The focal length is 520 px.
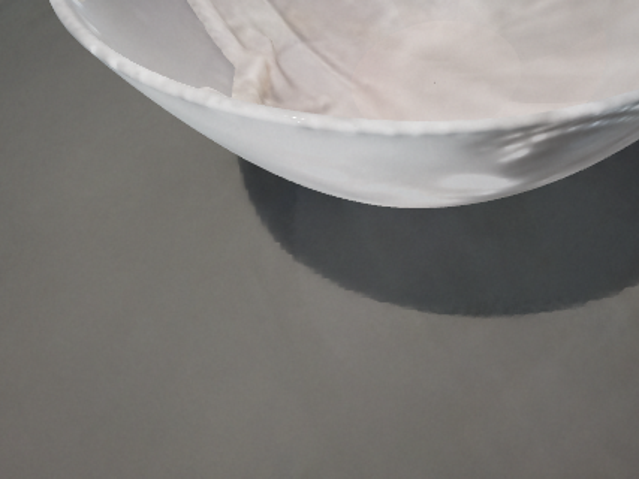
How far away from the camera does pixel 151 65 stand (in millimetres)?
232

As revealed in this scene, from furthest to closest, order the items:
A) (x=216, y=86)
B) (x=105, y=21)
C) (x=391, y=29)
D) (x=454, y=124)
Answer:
(x=391, y=29) → (x=216, y=86) → (x=105, y=21) → (x=454, y=124)

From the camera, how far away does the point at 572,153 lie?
172 millimetres

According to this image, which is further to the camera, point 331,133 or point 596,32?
point 596,32

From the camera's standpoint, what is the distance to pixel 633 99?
0.15 m

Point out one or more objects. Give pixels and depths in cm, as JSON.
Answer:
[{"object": "white bowl", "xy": [518, 159], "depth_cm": 16.6}]

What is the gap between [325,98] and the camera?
0.31 metres

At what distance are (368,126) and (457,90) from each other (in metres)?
0.17

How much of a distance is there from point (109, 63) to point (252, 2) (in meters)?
0.18

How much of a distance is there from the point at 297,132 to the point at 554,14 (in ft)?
0.74

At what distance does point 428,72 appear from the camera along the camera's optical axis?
0.31 m

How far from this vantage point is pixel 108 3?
237 millimetres

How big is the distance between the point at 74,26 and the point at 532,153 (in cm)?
16.1

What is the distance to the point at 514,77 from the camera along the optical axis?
0.957 feet

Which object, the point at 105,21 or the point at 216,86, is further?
the point at 216,86

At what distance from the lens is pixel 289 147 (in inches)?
6.66

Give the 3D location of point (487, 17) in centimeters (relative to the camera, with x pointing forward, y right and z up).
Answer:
(32.3, 10.4, 13.8)

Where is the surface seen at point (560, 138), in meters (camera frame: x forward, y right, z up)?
(0.156, 0.072, 0.030)
